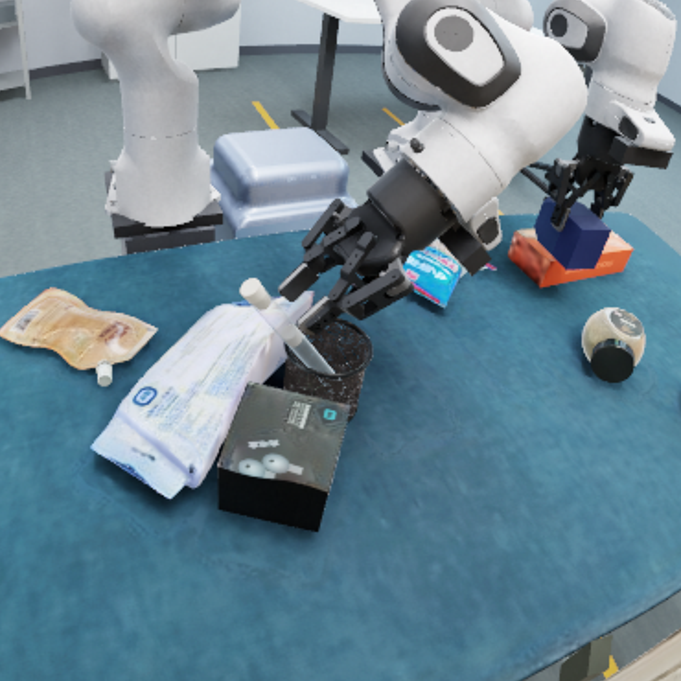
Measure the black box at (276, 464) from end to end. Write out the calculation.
Actual size ≈ 12.5 cm
Opposite edges: (263, 520), (295, 392)
Size in pixels = √((295 - 263)² + (520 - 392)²) = 132 px
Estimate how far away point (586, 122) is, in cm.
65.2
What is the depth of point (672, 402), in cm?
72.0
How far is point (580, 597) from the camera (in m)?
0.516
